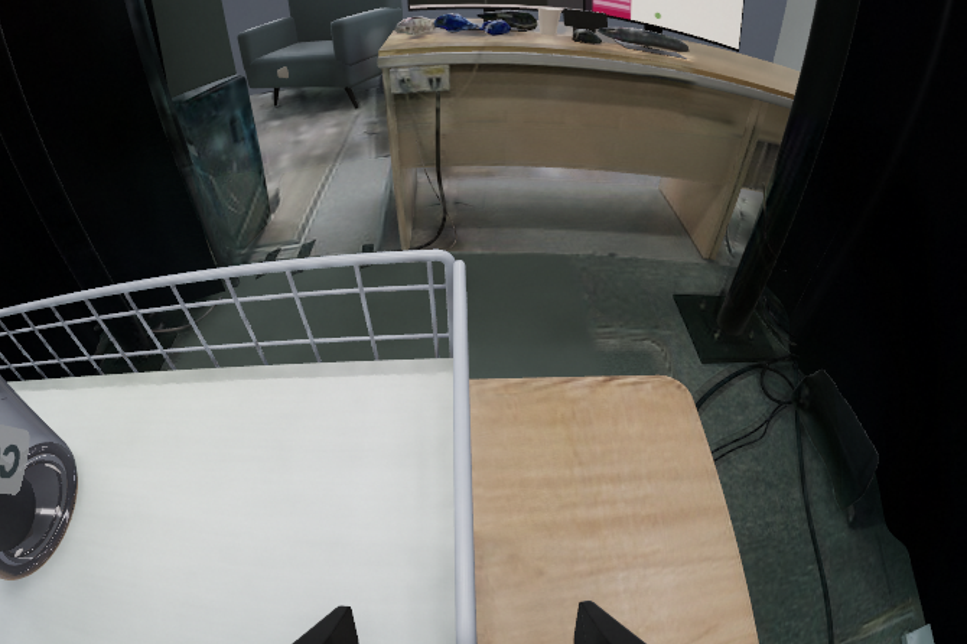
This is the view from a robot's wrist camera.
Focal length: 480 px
How much do the fingers need to go left or right to get in line with the spot at pixel (149, 402)? Answer in mm.
=> left by 141mm
To get the tool pointing straight at the spot at pixel (423, 637), which way do I go and by how much? Answer in mm.
=> left by 12mm, then down by 24mm
How far the fingers are from the spot at pixel (544, 604)? Answer in mm.
=> 248mm
What advance is still needed to bring the fingertips level with the spot at pixel (423, 637)? Answer in mm.
=> 19mm
Teleop check: in the wrist view, should I jog up or down to line up with the spot at pixel (149, 402), and how far? Answer in mm.
=> up by 25mm
Distance of the spot at pixel (149, 402) from the lens? Answer in mm.
=> 179mm
